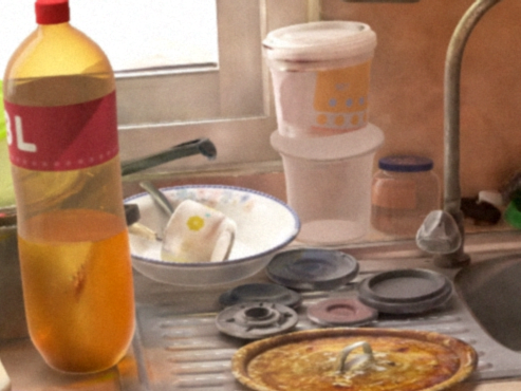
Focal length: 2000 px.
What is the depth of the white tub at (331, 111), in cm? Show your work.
Real size ≈ 10.3 cm
Opposite edges: (275, 104), (368, 96)
Size in the image = √((368 − 275)² + (104 − 96)²) = 93 px
Depth = focal length × real size ÷ size in the image = 2000 × 10.3 ÷ 93 = 221.5 cm
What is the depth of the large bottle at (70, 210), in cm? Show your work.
Real size ≈ 33.2 cm
Opposite edges: (52, 24), (87, 372)
Size in the image = √((87 − 52)² + (372 − 24)²) = 350 px
Depth = focal length × real size ÷ size in the image = 2000 × 33.2 ÷ 350 = 189.7 cm
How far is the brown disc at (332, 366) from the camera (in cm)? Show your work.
Real size ≈ 23.1 cm
Opposite edges: (230, 366), (476, 366)
Size in the image = 476 − 230 = 246 px
Depth = focal length × real size ÷ size in the image = 2000 × 23.1 ÷ 246 = 187.8 cm
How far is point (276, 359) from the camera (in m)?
1.930
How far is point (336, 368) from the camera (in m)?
1.873
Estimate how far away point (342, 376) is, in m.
1.859
